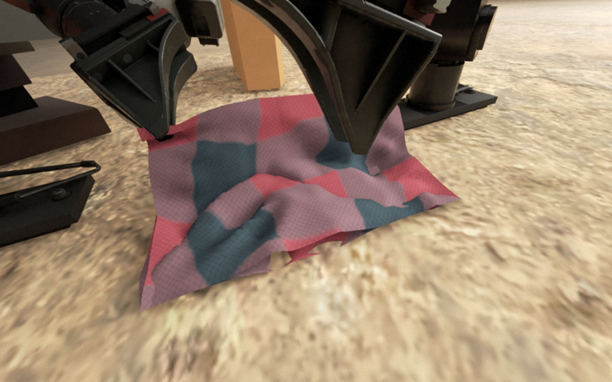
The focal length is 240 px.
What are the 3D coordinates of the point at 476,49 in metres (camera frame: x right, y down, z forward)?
(0.206, -0.170, 0.290)

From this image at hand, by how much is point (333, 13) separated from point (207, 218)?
164 mm

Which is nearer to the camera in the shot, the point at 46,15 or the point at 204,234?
the point at 204,234

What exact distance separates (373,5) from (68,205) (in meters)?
0.294

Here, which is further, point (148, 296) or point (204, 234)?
point (204, 234)

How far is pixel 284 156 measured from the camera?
0.244 metres

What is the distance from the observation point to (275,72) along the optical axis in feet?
1.651

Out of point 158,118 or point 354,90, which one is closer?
point 354,90

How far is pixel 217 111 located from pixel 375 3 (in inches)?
6.16

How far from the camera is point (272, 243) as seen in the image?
0.542ft

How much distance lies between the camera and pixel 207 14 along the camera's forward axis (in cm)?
25.6

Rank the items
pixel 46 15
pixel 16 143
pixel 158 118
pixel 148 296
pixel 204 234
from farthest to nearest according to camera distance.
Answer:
1. pixel 16 143
2. pixel 46 15
3. pixel 158 118
4. pixel 204 234
5. pixel 148 296

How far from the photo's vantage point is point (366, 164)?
0.265 m

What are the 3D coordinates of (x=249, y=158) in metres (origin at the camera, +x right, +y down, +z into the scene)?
(-0.054, -0.032, 0.233)

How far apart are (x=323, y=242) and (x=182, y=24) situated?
10.96 inches

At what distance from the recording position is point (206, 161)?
21.5 cm

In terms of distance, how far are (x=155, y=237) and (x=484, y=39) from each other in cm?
39.2

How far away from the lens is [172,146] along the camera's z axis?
8.52 inches

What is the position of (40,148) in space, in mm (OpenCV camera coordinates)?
(-372, -60, 338)

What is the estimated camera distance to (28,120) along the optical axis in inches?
13.19

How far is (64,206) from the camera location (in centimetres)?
22.5

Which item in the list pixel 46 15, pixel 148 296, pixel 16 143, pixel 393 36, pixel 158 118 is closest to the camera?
pixel 393 36

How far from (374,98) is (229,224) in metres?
0.148
